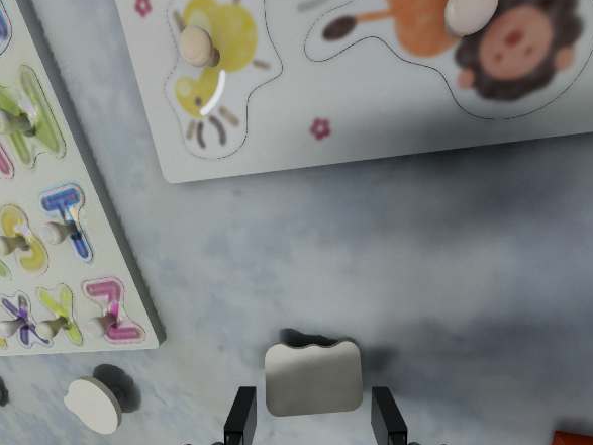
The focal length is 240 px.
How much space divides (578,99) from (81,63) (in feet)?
0.657

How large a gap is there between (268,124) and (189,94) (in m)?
0.037

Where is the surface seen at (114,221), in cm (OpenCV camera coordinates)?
(-9.9, -0.1, 13.9)

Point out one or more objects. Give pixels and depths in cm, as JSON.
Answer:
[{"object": "alphabet peg puzzle board", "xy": [29, 47], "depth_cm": 12.0}]

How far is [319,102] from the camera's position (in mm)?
90

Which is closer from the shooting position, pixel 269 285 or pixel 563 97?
pixel 563 97

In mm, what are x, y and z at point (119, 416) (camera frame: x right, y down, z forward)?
(-115, 127, 167)

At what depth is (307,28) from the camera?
8.4cm

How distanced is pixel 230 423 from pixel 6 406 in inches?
12.09

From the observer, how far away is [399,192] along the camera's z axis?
0.096 meters

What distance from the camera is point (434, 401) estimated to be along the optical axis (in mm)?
117

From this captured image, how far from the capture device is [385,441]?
9.0 cm

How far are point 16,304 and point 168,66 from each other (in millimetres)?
204

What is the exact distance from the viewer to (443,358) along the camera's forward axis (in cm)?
10.9

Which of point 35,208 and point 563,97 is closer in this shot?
point 563,97

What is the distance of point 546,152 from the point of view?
0.079m

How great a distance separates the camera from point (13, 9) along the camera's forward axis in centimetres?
11.6

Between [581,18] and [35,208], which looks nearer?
[581,18]
